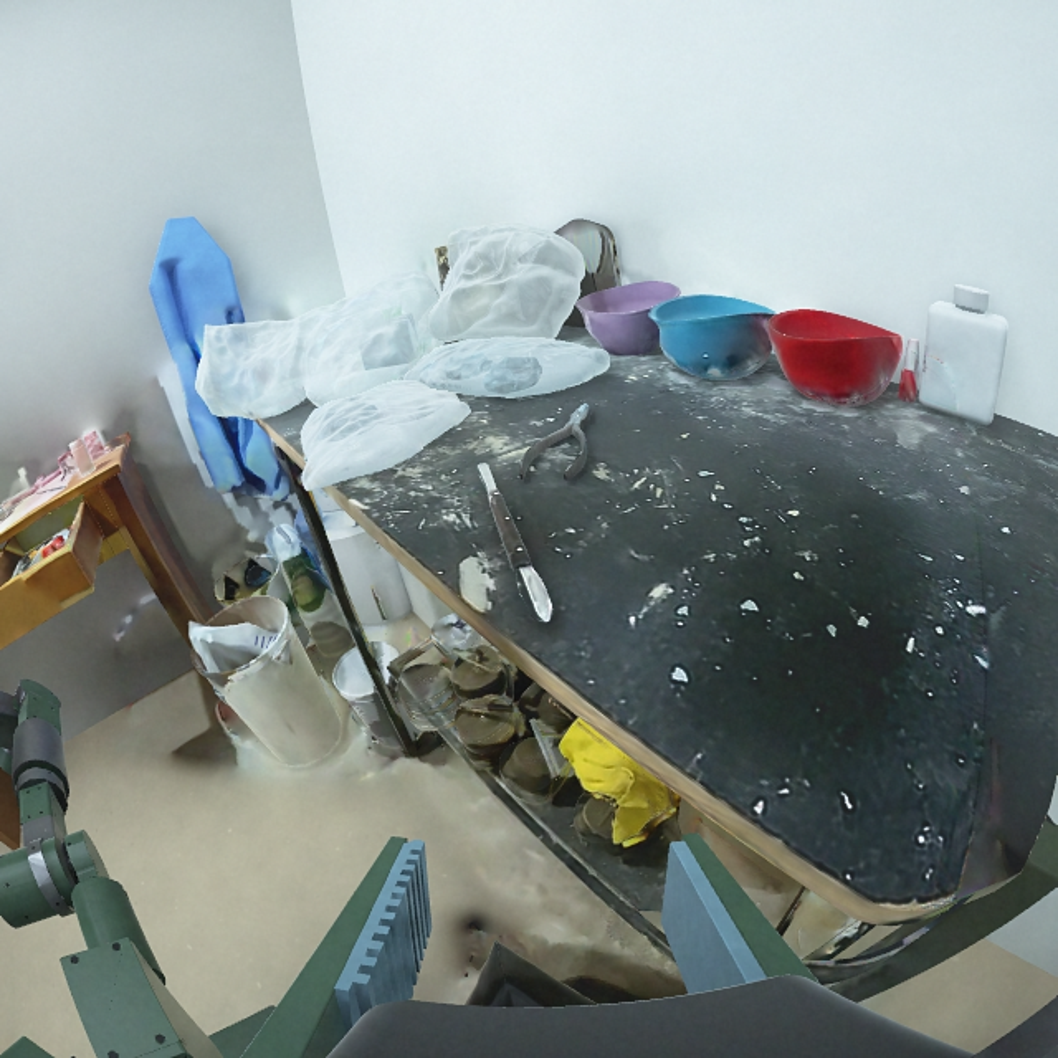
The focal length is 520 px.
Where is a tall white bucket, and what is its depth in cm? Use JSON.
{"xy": [273, 705], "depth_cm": 106.7}
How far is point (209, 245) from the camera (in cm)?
110.2
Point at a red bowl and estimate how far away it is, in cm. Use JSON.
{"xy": [829, 369], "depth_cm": 36.4}
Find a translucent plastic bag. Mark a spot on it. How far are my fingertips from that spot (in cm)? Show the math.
Where the fingertips would meet: pixel (545, 891), depth ≈ 8.9 cm
Translucent plastic bag: pixel (377, 417), depth ≈ 43.0 cm
Forward = object depth - fingertip depth = 43.0 - 8.9 = 34.1 cm
Right of the fingertips ≈ -13.5 cm
Down from the fingertips ≈ -17.2 cm
Total distance = √(forward² + right² + down²) = √(34.1² + (-13.5)² + (-17.2)²) = 40.5 cm
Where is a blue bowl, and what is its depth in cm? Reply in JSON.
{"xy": [723, 354], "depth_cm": 43.6}
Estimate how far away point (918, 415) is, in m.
0.368
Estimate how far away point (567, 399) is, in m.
0.488
